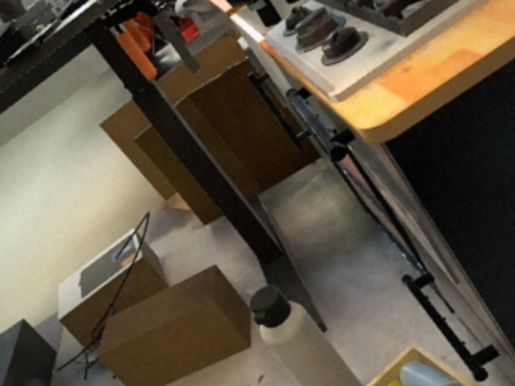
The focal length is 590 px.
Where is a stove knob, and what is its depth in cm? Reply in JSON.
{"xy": [340, 38], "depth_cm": 54.0}
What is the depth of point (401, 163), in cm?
49.3
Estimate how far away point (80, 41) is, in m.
1.20
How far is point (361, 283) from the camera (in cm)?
116.0
